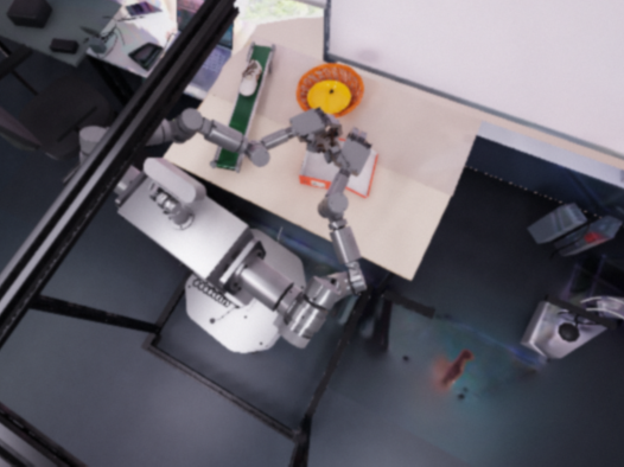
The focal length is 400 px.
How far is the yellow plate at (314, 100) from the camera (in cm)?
185.1
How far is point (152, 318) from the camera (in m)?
2.329
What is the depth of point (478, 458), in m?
1.965
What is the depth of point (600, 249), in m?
2.244
